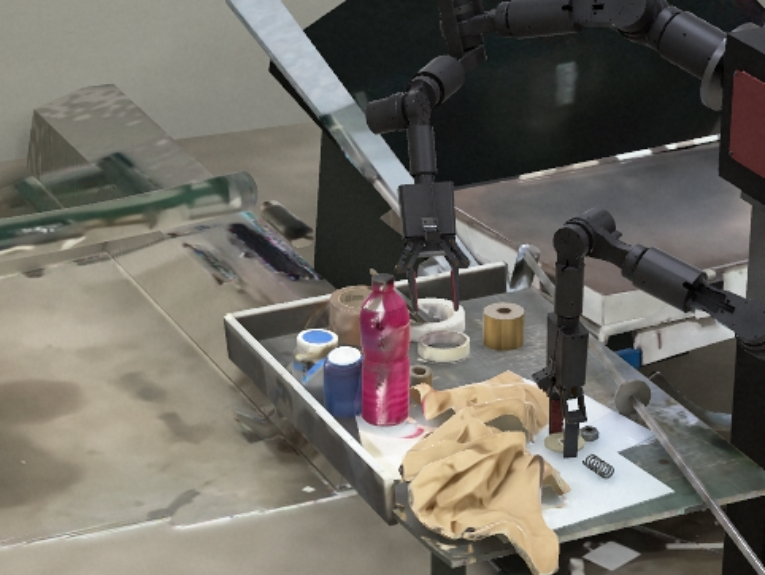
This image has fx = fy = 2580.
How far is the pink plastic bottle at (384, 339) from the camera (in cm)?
455.7
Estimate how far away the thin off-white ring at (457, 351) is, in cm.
464.4
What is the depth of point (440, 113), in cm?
571.9
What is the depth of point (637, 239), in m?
5.078
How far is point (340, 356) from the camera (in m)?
4.370
